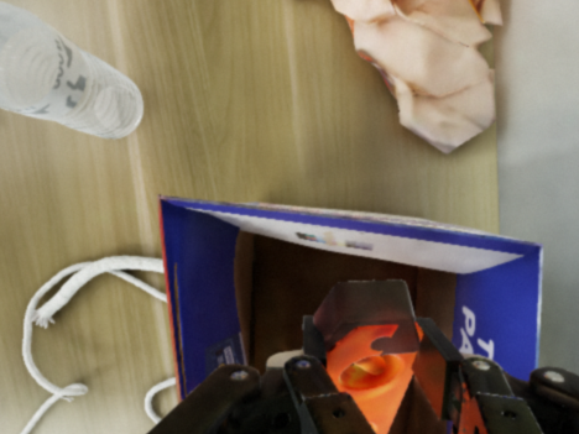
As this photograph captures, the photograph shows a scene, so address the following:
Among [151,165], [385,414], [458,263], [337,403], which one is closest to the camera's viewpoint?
[337,403]

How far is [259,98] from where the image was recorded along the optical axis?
40.0cm

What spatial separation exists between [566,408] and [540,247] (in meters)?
0.077

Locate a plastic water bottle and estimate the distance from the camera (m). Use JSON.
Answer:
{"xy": [56, 64], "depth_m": 0.264}

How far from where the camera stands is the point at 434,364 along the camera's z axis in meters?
0.133

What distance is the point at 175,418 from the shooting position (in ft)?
0.301

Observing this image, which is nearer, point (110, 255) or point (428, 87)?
point (428, 87)

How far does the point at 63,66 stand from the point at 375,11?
0.237 meters

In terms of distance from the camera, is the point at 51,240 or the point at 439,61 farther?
the point at 51,240

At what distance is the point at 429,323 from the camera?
153 mm

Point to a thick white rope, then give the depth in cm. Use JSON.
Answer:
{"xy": [119, 263], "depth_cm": 39.6}

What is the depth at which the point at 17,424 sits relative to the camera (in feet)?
1.405

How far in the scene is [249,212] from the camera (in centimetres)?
17.8

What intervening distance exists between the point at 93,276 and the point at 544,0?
447 millimetres

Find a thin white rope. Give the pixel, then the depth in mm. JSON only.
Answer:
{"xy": [73, 390], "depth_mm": 386}

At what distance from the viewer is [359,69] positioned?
1.294 ft

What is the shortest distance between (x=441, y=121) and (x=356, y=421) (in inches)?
12.96

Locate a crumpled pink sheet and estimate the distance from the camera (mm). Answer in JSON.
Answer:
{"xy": [444, 77], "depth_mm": 351}

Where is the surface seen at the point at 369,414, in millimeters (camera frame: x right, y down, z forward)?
(37, 91, 180)

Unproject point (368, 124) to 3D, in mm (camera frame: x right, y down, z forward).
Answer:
(76, -88, 396)

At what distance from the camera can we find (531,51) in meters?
0.326
